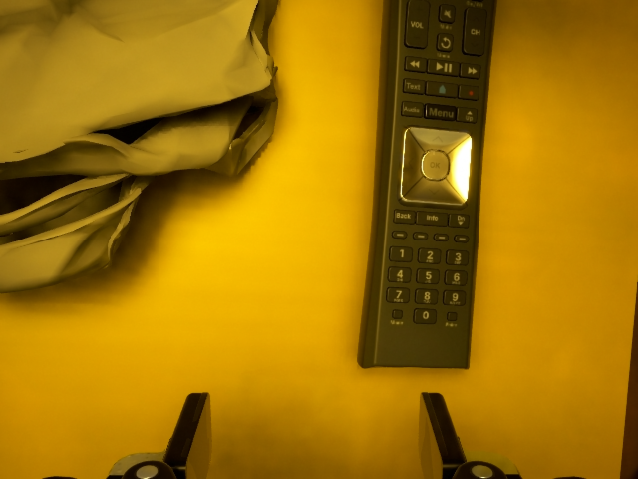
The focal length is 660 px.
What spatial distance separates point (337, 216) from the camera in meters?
0.319

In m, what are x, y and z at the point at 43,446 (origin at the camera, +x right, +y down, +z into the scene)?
(-0.123, 0.092, 0.296)

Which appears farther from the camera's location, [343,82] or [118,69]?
[343,82]

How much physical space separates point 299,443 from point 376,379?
48 millimetres

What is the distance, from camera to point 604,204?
34.6cm

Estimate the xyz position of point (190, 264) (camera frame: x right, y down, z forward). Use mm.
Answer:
(-59, 12, 306)

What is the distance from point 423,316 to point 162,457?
16.2 centimetres

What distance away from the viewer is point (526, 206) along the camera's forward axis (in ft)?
1.107

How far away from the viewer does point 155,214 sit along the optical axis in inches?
11.90

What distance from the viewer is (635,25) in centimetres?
34.6

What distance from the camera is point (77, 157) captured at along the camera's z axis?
21.9 centimetres

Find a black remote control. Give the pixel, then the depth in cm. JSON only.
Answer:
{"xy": [433, 247], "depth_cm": 30.3}

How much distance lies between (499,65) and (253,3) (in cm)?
13.6

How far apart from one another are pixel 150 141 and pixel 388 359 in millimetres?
142

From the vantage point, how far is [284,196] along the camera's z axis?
31.3cm

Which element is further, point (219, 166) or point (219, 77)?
point (219, 166)

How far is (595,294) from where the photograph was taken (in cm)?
34.7

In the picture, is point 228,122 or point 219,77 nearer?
point 219,77
